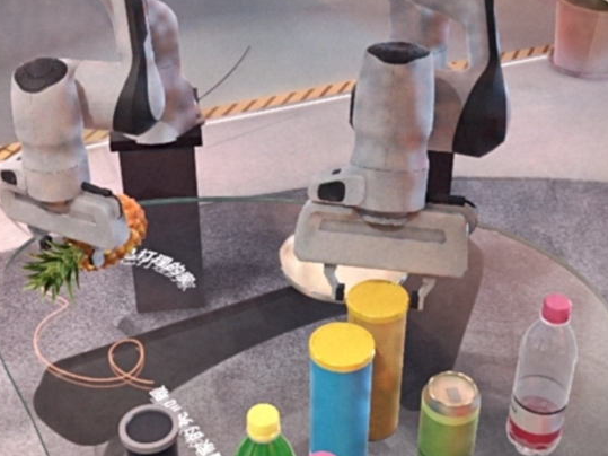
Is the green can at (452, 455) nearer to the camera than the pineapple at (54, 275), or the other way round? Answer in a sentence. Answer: Of the green can at (452, 455) and the pineapple at (54, 275), the one nearer the lens is the green can.
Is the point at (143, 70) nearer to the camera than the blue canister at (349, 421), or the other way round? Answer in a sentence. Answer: Of the point at (143, 70) and the blue canister at (349, 421), the one nearer the lens is the blue canister at (349, 421).
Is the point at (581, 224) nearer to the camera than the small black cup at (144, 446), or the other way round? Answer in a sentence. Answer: Of the point at (581, 224) and the small black cup at (144, 446), the one nearer the lens is the small black cup at (144, 446).
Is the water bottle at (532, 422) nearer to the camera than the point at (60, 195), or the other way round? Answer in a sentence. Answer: Of the water bottle at (532, 422) and the point at (60, 195), the one nearer the lens is the water bottle at (532, 422).
